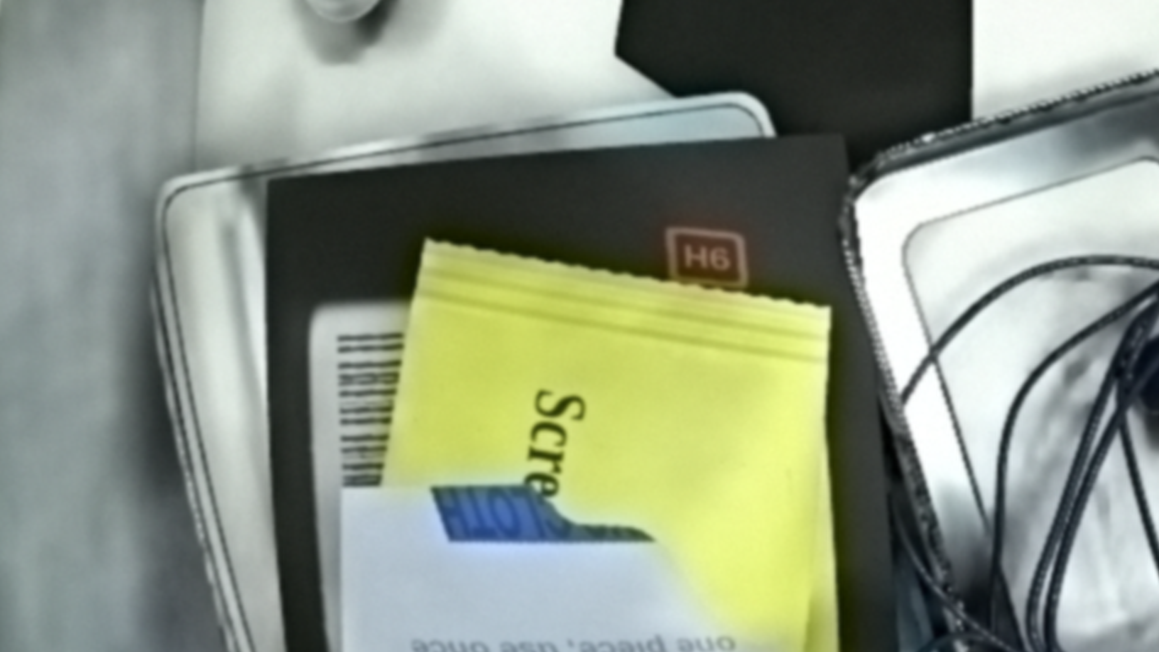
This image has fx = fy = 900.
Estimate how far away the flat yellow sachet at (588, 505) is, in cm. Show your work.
Actual size ~ 5.9 cm
Endpoints: (382, 470), (815, 544)
Size in the image = sqrt((815 - 382)**2 + (544 - 470)**2) = 439 px
Distance = focal length * actual size / size in the image = 900 * 5.9 / 439 = 12.1 cm
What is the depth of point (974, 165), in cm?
14.5
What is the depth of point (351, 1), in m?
0.133
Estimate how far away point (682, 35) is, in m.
0.148
